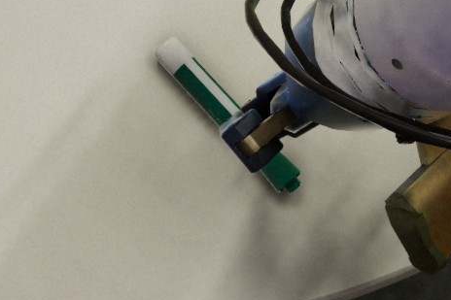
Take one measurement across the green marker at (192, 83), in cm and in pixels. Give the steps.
Actual size ≈ 1.8 cm
Edge pixels: (185, 91), (206, 71)
Size in the image = √((206 - 185)² + (91 - 71)²) = 29 px
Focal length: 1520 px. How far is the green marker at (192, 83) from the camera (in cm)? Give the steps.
Depth = focal length × actual size / size in the image = 1520 × 1.8 / 29 = 94.3 cm
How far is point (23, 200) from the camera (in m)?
0.892
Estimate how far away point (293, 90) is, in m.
0.773
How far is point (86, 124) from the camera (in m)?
0.916
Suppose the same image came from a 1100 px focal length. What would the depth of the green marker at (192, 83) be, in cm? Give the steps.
Depth = focal length × actual size / size in the image = 1100 × 1.8 / 29 = 68.3 cm
